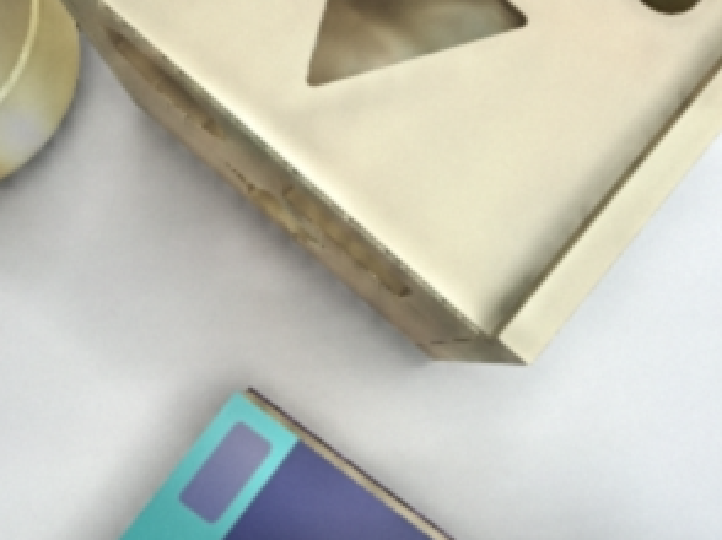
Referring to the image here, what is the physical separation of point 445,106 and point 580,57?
3.2 centimetres

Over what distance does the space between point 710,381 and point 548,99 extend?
17.3 centimetres

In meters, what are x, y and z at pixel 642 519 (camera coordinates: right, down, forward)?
(0.100, 0.088, 0.290)

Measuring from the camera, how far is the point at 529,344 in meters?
0.156

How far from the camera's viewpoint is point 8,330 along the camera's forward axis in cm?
28.8

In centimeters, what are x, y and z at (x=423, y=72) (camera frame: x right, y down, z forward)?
(1.3, -4.1, 16.9)

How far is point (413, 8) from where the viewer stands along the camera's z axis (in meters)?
0.300

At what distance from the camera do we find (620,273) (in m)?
0.299

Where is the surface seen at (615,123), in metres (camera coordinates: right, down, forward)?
(0.054, -0.031, 0.170)

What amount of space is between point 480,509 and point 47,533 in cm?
14.2

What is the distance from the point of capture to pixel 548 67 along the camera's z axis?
171 millimetres

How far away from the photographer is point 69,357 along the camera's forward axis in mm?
288

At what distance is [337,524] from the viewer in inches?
9.69

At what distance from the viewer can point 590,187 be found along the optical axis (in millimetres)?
168

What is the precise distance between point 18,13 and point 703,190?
23.9cm

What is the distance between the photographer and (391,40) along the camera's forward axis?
29.9cm

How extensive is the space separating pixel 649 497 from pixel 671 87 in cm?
17.4
